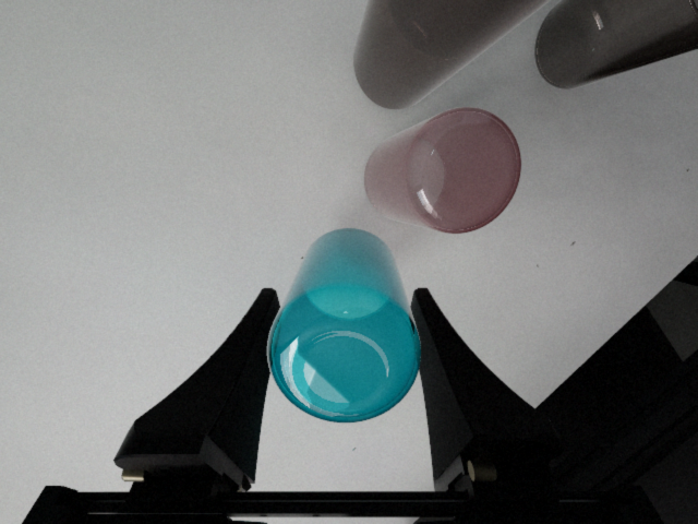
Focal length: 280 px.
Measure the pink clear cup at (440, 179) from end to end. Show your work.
Physical span ≈ 9.8 cm
Endpoints: (376, 210), (518, 143)
Apparent span = √((518 − 376)² + (210 − 143)²) = 157 px
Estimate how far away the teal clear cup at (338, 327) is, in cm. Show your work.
Physical span ≈ 5.8 cm
Endpoints: (267, 350), (410, 306)
Apparent span = √((410 − 267)² + (350 − 306)²) = 150 px
Depth = focal length × physical span / apparent span = 280 × 5.8 / 150 = 10.8 cm
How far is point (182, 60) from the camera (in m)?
0.20
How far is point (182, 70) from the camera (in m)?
0.20
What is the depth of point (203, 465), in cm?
7.3
